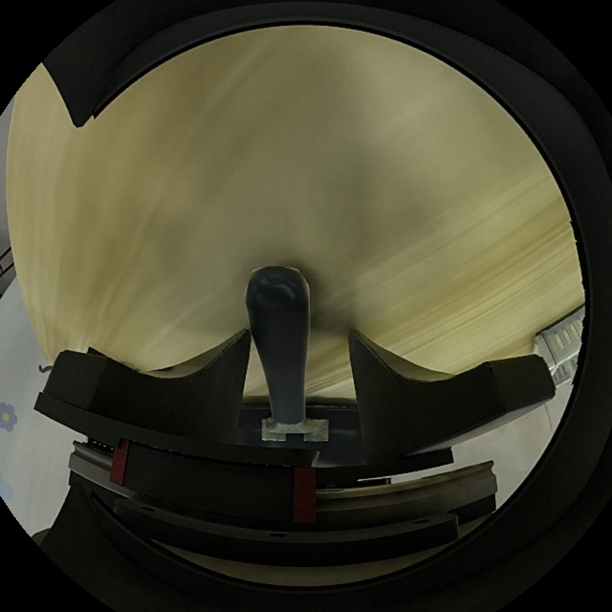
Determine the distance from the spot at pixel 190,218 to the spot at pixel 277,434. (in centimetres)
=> Best guess: 20.4 centimetres.
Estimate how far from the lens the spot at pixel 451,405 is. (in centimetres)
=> Somewhere near 4.5 centimetres.
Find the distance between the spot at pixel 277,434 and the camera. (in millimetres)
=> 216 millimetres or so.
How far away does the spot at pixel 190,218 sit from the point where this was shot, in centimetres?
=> Somewhere near 9.0 centimetres.
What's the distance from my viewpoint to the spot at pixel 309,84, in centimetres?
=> The camera is 5.4 centimetres from the spot at pixel 309,84.
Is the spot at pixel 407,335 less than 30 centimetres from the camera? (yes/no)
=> yes
